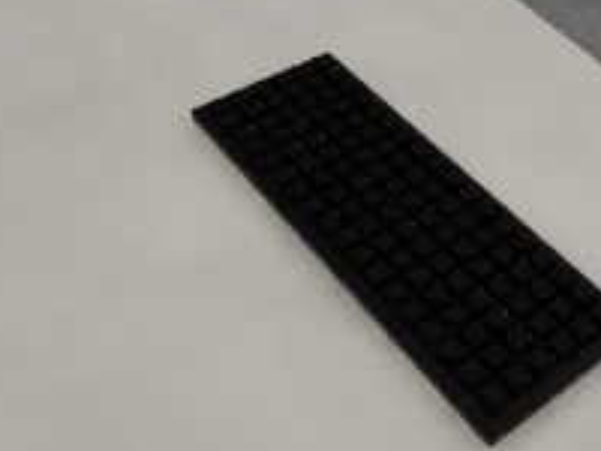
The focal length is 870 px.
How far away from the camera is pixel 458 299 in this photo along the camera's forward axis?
1.828 feet

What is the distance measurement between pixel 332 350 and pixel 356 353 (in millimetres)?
15

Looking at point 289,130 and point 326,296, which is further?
point 289,130

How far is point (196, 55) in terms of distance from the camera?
773 millimetres

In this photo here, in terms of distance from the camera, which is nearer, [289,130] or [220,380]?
[220,380]

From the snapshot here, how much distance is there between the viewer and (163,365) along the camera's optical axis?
56.4 cm

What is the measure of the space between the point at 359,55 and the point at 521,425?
375 mm

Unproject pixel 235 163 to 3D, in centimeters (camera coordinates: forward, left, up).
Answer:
(66.9, 4.6, 4.7)

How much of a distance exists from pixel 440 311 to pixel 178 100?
30.4 cm

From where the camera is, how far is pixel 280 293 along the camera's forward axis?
593mm

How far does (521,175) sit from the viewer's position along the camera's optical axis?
0.646 metres

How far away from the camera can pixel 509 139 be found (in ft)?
2.210

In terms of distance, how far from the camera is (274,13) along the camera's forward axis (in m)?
0.809

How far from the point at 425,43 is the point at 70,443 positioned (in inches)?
17.24

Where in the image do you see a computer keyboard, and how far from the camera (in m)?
(314, 145), 0.656 m

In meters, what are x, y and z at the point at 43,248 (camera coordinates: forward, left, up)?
(0.638, 0.171, -0.014)

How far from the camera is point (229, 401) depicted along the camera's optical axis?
542mm
